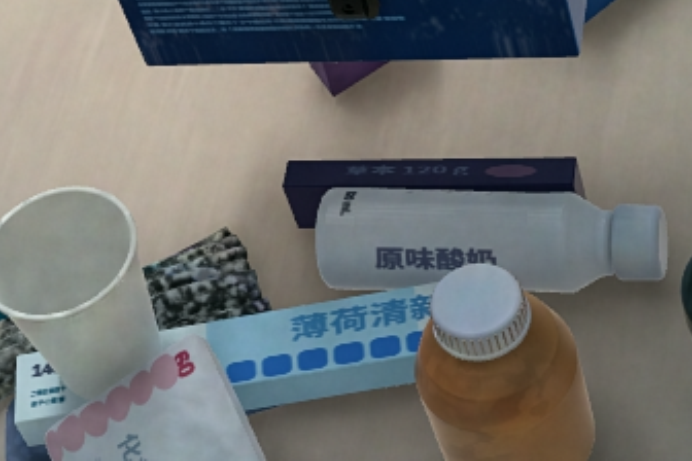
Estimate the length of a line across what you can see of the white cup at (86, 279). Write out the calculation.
Real size: about 7.2 cm
Edges: (24, 337), (137, 234)
Size in pixels = sqrt((137 - 24)^2 + (337 - 234)^2) = 153 px
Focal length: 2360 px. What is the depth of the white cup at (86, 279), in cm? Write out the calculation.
Depth = focal length * real size / size in pixels = 2360 * 7.2 / 153 = 111.1 cm
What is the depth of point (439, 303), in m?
1.005
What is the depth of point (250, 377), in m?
1.112
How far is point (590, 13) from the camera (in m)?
1.232
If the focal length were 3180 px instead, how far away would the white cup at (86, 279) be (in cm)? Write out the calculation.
Depth = focal length * real size / size in pixels = 3180 * 7.2 / 153 = 149.6 cm
